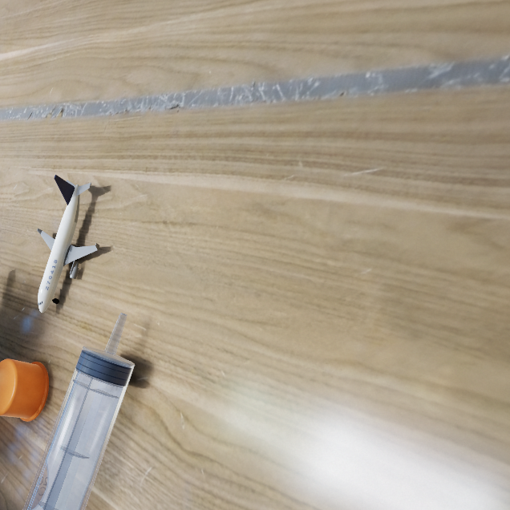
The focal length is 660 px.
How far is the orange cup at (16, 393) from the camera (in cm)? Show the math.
Real size ≈ 5.5 cm
Edges: (12, 416), (24, 361)
Apparent size = √((24 - 12)² + (416 - 361)²) = 56 px
Distance = focal length · real size / apparent size = 660 · 5.5 / 56 = 64.8 cm
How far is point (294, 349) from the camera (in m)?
0.461
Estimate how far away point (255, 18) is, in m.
0.597
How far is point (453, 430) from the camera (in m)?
0.367
